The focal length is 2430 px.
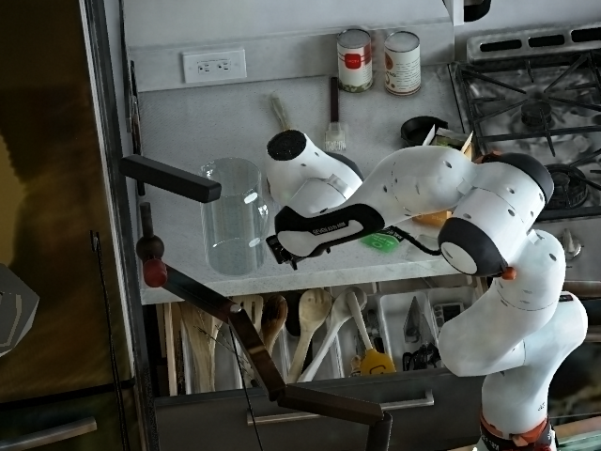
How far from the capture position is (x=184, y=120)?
16.195 feet

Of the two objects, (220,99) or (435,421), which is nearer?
(435,421)

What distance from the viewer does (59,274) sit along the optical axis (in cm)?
420.4

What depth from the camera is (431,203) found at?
380.3 cm

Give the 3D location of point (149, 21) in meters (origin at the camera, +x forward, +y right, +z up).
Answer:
(4.942, -0.307, 0.416)

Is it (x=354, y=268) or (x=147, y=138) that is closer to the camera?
(x=354, y=268)

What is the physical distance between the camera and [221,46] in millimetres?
4966

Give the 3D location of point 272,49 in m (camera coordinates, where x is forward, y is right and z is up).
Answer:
(4.982, -0.057, 0.362)

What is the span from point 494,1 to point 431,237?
631 mm

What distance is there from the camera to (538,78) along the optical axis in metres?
4.983

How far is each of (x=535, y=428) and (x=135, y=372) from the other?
0.796 m

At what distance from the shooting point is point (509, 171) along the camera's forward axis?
3779 millimetres

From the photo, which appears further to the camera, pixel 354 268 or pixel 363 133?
pixel 363 133

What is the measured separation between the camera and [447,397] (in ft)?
14.466

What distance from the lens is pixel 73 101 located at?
13.093ft

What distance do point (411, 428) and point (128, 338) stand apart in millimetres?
552

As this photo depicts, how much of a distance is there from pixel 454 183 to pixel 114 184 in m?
0.714

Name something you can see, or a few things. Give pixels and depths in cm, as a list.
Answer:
- spatula [372, 358]: 450.9 cm
- clear container [242, 231]: 447.2 cm
